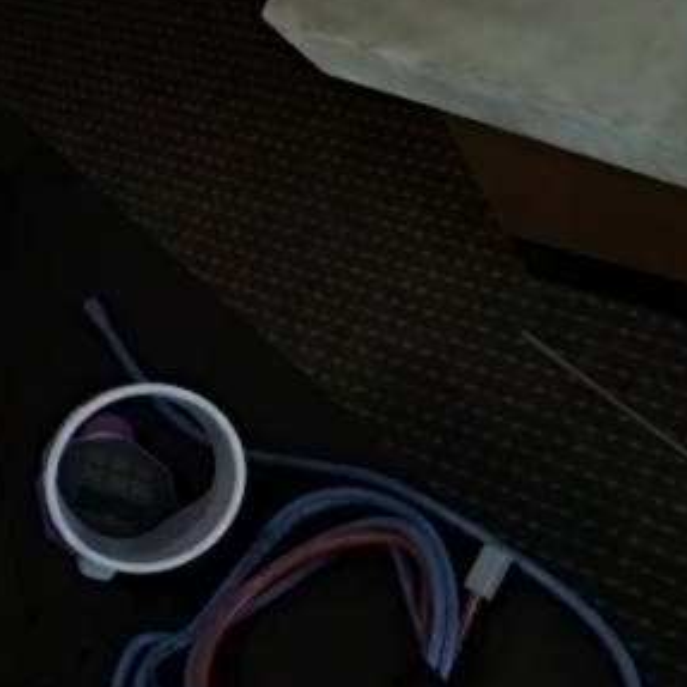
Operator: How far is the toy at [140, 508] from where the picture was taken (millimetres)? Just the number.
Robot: 678
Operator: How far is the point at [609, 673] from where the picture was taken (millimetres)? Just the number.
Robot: 559
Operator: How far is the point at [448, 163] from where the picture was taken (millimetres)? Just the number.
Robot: 1718
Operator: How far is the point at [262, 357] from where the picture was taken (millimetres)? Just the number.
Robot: 732
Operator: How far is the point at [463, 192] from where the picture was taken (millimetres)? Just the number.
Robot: 1682
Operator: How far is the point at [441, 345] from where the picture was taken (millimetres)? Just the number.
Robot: 1567
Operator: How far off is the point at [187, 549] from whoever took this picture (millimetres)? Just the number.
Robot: 643
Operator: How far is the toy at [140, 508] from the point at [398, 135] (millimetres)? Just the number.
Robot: 1168
